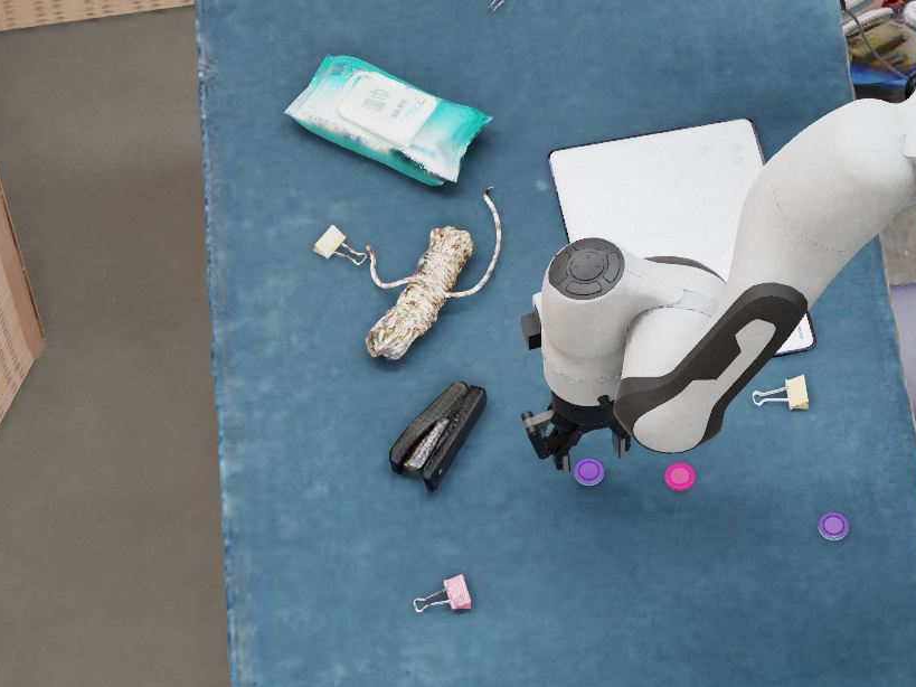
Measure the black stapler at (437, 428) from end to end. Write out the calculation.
Actual span ≈ 11.3 cm
Edges: (411, 473), (465, 382)
Apparent span = √((465 − 411)² + (473 − 382)²) = 106 px
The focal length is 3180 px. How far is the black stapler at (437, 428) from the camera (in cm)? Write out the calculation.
Distance from the camera = focal length × actual span ÷ apparent span = 3180 × 11.3 ÷ 106 = 339.0 cm
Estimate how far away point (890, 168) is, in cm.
265.3
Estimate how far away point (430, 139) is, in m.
3.381
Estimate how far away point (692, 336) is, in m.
2.903
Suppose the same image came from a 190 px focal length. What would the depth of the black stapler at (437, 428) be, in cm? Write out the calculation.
Distance from the camera = focal length × actual span ÷ apparent span = 190 × 11.3 ÷ 106 = 20.3 cm
